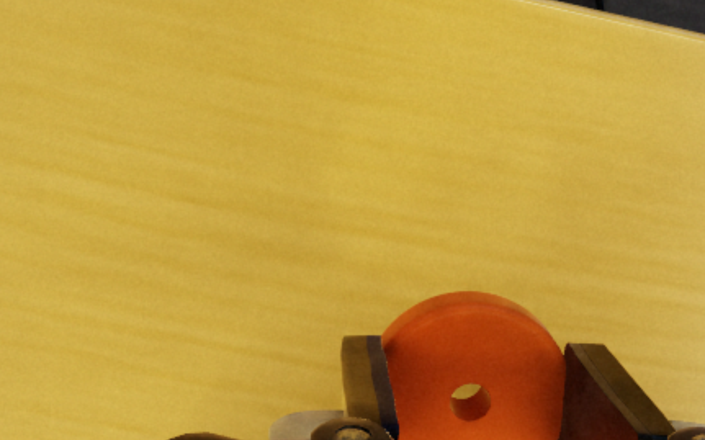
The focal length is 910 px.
How distant is point (x=69, y=71) from point (x=0, y=360)? Answer in m. Round it. Answer: 0.08
whats closer to the camera point (x=69, y=71) or point (x=349, y=359) Answer: point (x=349, y=359)
How far is point (x=604, y=26) from where the picture was taken? Answer in m. Round it. Answer: 0.22
